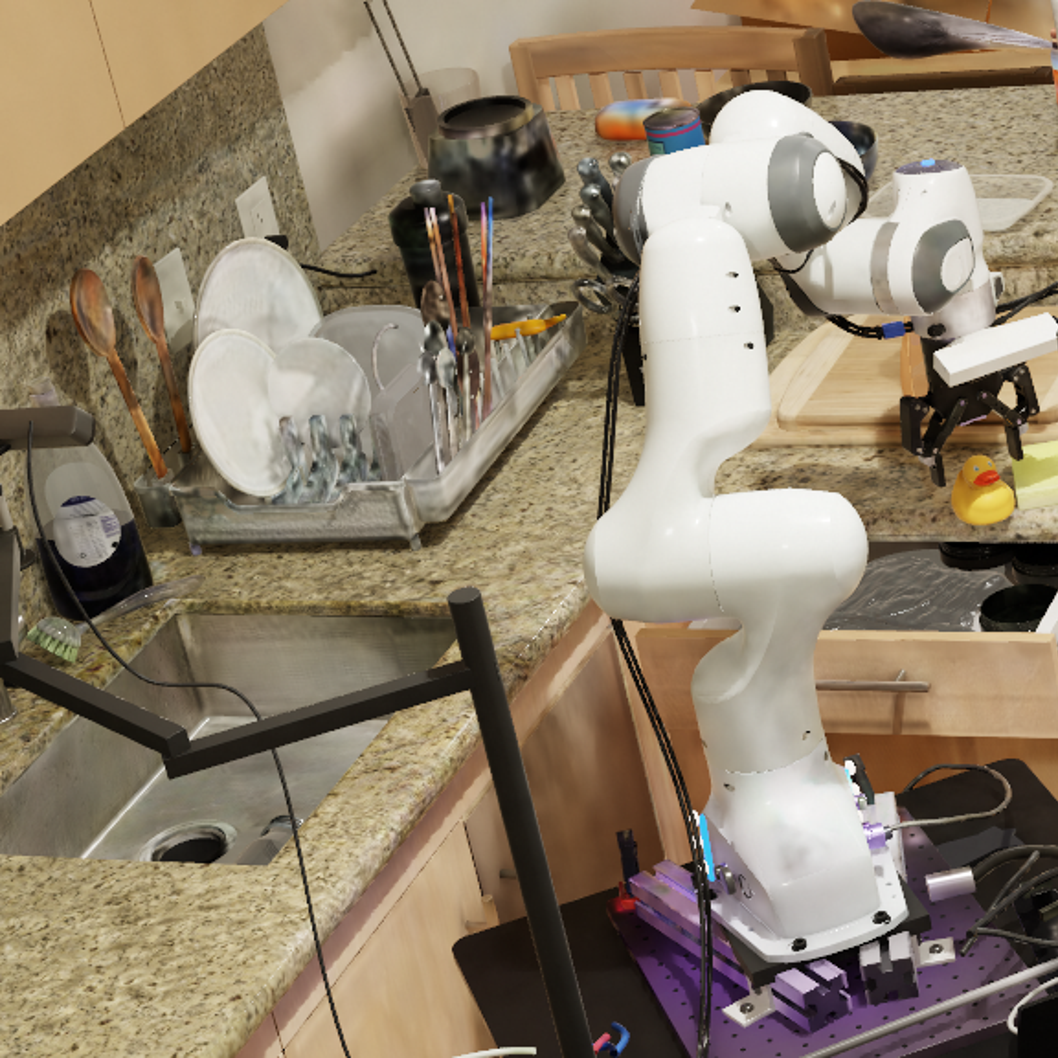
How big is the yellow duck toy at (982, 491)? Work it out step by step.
Physical size: about 7.3 cm
Opposite edges: (982, 455), (982, 524)
Apparent size = 524 - 455 = 69 px
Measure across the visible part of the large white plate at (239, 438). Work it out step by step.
Physical size: about 19.3 cm
Opposite edges: (224, 328), (248, 495)
Apparent size = sqrt((248 - 224)^2 + (495 - 328)^2) = 169 px
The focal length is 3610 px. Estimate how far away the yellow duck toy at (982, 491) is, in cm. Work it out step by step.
Depth = focal length * physical size / apparent size = 3610 * 7.3 / 69 = 381.9 cm
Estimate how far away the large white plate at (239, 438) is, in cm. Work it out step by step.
Depth = focal length * physical size / apparent size = 3610 * 19.3 / 169 = 412.3 cm
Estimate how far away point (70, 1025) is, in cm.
325.8
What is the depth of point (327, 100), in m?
4.64
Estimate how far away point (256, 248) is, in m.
4.19
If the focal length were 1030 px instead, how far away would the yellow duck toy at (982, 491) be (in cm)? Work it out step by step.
Depth = focal length * physical size / apparent size = 1030 * 7.3 / 69 = 109.0 cm
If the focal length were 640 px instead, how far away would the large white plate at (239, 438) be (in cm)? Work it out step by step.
Depth = focal length * physical size / apparent size = 640 * 19.3 / 169 = 73.1 cm
